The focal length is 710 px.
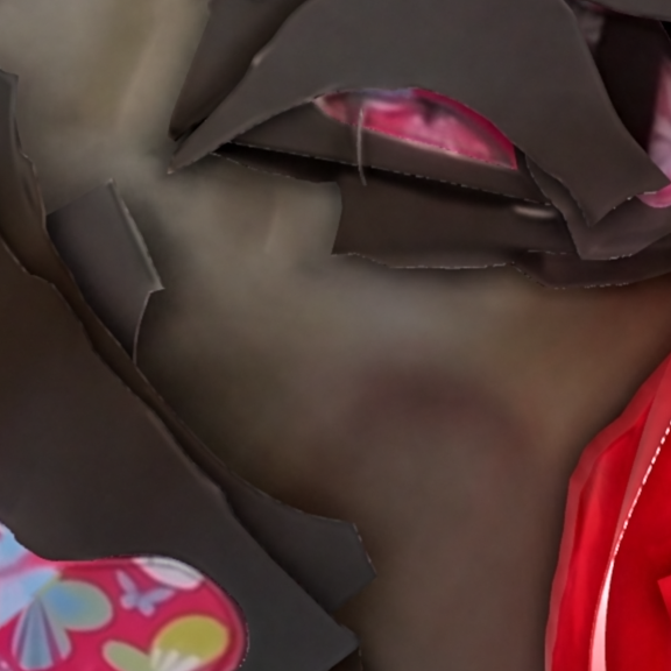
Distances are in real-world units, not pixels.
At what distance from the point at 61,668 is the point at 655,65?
24.3cm

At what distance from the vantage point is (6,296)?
0.610 feet

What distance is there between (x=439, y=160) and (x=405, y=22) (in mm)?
41

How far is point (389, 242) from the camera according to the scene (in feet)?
0.655

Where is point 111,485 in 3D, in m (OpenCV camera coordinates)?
(-0.059, 0.041, 0.181)

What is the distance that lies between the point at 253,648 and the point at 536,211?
139mm

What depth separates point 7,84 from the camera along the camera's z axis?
18.7 cm

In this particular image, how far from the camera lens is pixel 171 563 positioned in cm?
17.8

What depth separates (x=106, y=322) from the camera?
0.193 meters

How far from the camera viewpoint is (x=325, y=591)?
0.174 metres

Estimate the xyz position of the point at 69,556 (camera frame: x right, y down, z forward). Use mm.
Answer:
(-72, 64, 183)

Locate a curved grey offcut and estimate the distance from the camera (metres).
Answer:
(431,15), 0.189 metres

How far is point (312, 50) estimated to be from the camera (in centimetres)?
19.7

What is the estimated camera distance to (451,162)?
0.634 feet
